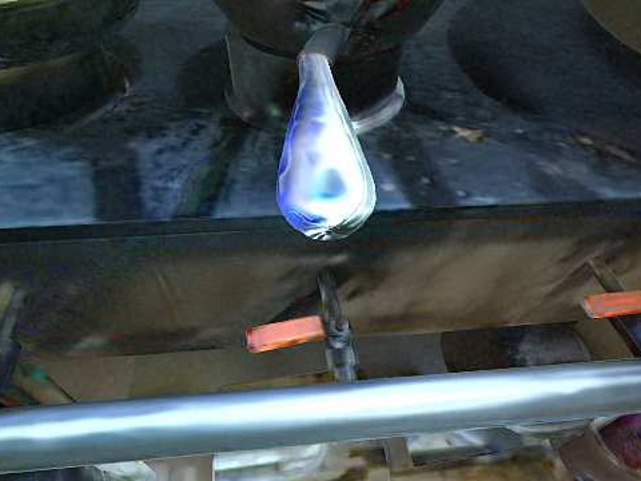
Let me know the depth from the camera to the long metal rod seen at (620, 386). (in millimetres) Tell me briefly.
288 mm or so.
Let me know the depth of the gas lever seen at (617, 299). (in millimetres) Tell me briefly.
310 mm or so.
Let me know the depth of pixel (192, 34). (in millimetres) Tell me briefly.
515 mm or so.
